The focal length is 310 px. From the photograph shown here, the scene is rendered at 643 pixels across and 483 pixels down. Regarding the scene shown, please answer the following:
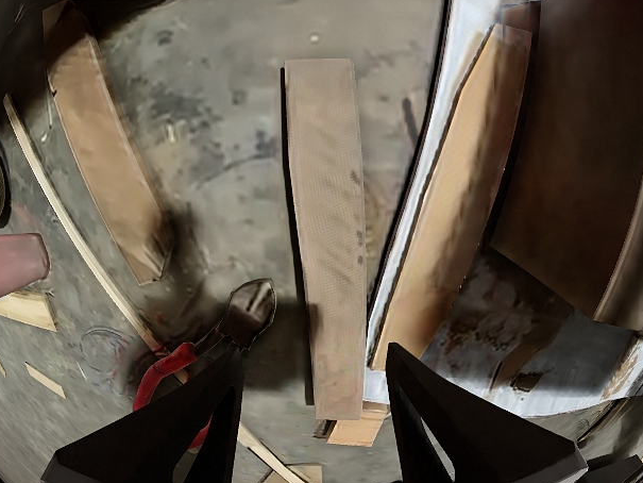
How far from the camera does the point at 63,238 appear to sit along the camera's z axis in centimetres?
18.8

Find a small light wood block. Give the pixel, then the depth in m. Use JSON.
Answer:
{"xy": [340, 435], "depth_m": 0.212}

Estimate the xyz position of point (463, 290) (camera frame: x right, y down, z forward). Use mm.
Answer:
(90, 31, 179)

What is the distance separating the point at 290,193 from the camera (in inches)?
6.82

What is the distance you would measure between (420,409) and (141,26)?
24.7cm

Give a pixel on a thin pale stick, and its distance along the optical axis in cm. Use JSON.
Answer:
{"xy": [22, 139], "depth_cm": 15.8}

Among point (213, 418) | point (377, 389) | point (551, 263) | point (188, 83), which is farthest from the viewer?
point (377, 389)

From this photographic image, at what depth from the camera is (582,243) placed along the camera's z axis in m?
0.092

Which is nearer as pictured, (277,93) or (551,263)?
(551,263)

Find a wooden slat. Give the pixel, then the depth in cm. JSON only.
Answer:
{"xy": [315, 131], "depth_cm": 15.2}

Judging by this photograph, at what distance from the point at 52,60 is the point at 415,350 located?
33.9 cm

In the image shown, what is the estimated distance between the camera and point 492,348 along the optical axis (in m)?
0.191

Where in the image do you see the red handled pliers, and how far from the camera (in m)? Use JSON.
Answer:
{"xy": [251, 304], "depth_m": 0.184}

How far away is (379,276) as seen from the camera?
0.609ft

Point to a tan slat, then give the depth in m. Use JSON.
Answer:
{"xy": [476, 176], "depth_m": 0.154}

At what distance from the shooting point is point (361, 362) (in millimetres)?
182

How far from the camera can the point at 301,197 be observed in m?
0.161

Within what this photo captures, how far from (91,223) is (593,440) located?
2.116 ft

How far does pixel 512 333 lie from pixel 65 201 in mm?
353

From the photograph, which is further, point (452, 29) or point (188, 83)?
point (188, 83)

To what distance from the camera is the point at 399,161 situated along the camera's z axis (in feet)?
0.543

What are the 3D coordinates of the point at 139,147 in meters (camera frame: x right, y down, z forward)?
(-0.117, -0.061, 0.167)
